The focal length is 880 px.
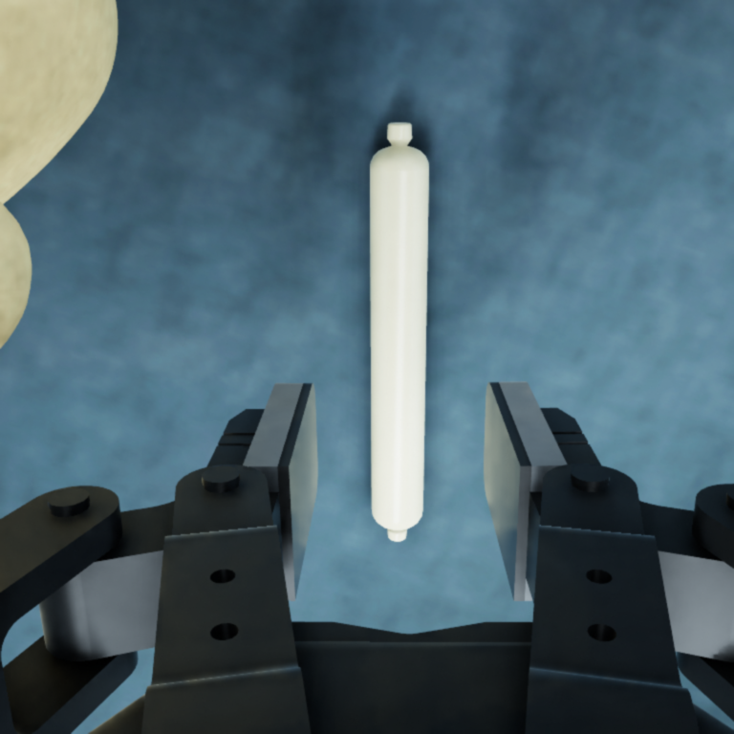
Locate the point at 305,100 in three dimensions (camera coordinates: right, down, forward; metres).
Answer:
(-0.013, -0.056, 0.185)

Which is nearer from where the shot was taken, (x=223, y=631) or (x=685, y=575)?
(x=223, y=631)

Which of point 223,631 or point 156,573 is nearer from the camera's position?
point 223,631

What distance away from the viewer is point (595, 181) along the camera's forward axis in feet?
0.622

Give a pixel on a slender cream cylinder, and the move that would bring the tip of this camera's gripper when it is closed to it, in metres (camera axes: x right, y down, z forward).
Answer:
(404, 205), offset (0.002, -0.047, 0.025)

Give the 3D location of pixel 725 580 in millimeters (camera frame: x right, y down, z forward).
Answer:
(44, 26, 107)

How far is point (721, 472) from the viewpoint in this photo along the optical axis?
0.698 feet

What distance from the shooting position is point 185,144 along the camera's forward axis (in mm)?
189

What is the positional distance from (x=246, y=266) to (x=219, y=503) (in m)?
0.096

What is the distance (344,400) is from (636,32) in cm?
10.2

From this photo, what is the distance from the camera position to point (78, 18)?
0.122m

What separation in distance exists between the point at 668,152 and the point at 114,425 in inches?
5.56

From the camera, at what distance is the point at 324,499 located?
21.8 centimetres

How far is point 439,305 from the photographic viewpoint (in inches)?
7.87

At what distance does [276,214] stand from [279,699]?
5.55 inches

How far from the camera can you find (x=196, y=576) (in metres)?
0.086

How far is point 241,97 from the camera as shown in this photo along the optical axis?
0.185 metres

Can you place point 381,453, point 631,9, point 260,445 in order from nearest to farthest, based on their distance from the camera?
point 260,445 < point 631,9 < point 381,453
